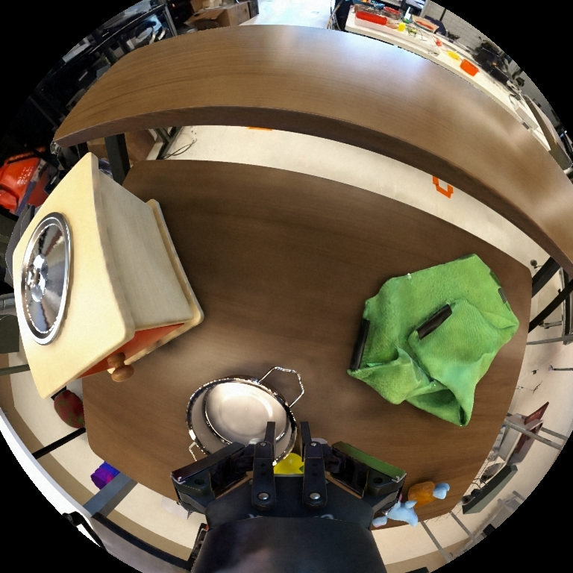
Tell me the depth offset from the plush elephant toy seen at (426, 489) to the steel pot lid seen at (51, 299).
-6.4 cm.
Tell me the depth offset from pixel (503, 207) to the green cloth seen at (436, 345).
10.3 cm.
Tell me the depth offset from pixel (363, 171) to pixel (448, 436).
-77.3 cm.
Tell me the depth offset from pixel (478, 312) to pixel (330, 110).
-10.9 cm.
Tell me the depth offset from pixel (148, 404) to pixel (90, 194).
-9.7 cm.
